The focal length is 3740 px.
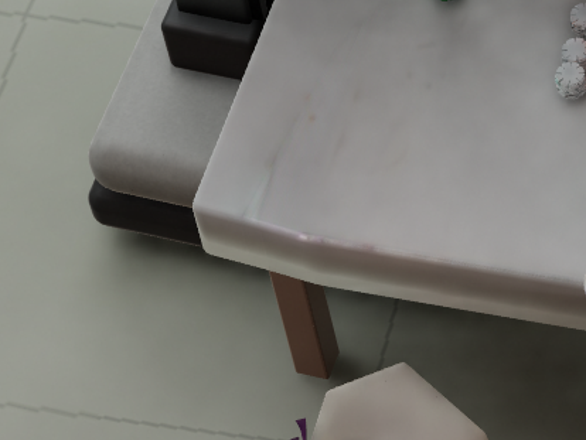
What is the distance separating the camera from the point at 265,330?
469.6 centimetres

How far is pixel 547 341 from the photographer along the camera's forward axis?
4626 mm

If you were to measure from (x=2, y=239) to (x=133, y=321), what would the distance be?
0.227 meters

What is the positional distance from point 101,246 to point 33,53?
0.340 m

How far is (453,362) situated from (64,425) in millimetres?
490

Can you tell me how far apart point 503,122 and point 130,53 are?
86.7 centimetres

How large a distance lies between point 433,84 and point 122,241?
2.177 feet

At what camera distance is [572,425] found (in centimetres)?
455.3

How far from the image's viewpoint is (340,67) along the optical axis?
14.196 ft

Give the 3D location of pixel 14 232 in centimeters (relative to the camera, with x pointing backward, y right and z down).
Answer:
(-483.8, -35.9, 1.6)

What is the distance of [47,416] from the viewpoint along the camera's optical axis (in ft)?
15.320

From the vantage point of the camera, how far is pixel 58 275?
479.0 centimetres

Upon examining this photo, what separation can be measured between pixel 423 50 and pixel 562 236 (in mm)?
315

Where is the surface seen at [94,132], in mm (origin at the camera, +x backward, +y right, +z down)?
(-4912, -261, -115)

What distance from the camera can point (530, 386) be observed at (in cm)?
459.2

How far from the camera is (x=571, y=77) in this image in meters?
4.235

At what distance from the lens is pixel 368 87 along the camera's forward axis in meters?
4.305

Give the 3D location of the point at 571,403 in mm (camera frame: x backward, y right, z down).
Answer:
(-4570, 340, 225)
